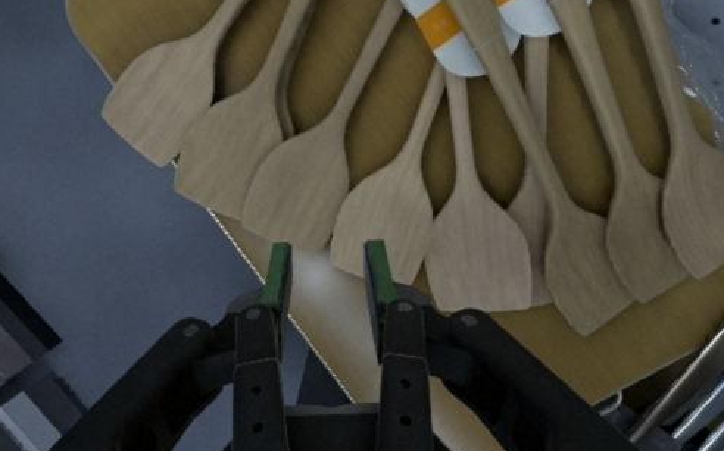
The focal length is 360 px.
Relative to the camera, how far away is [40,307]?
0.96 m

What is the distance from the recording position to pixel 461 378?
11.9 centimetres

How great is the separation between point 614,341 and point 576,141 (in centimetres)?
18.5

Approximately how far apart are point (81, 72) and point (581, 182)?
3.636 ft

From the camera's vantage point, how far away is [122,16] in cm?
27.9

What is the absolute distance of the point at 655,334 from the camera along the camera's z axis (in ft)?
1.16

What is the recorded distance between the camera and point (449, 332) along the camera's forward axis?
11.4 centimetres

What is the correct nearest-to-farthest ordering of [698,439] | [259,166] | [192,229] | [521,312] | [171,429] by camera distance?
[171,429] < [259,166] < [521,312] < [698,439] < [192,229]

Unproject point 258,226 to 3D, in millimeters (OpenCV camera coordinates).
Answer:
(-92, -1, 298)

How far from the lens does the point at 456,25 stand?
249mm

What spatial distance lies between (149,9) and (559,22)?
12.86 inches

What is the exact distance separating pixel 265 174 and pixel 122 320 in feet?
3.20

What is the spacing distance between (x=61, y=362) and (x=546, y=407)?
1364 millimetres

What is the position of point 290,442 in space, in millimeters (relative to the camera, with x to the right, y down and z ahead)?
(-17, 49, 84)

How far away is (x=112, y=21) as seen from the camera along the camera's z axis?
0.28 metres

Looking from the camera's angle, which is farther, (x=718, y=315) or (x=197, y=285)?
(x=197, y=285)

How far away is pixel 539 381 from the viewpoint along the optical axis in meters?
0.10

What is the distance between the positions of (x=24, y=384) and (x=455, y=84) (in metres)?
1.46

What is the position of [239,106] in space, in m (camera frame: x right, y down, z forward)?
(-0.103, -0.099, 0.275)

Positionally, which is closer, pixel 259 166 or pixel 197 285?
pixel 259 166

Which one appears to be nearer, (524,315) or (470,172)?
(470,172)

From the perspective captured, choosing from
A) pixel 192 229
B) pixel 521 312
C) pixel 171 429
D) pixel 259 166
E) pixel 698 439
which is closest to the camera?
pixel 171 429

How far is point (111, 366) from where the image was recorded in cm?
100.7
